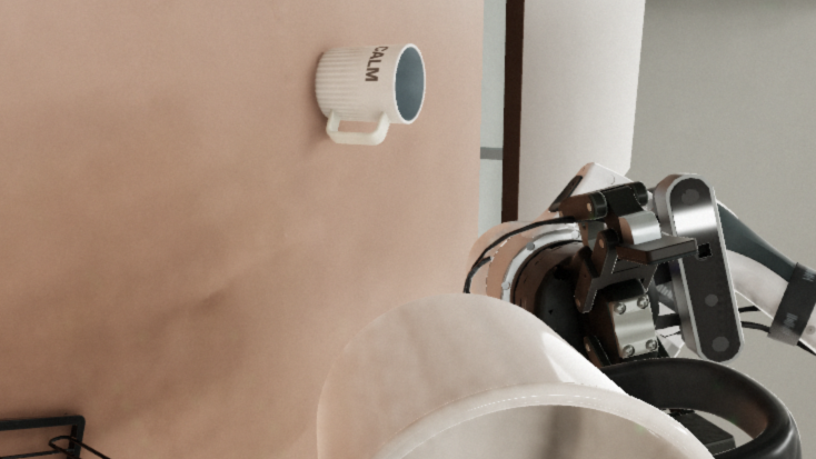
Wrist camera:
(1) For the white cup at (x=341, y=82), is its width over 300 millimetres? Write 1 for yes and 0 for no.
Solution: 0
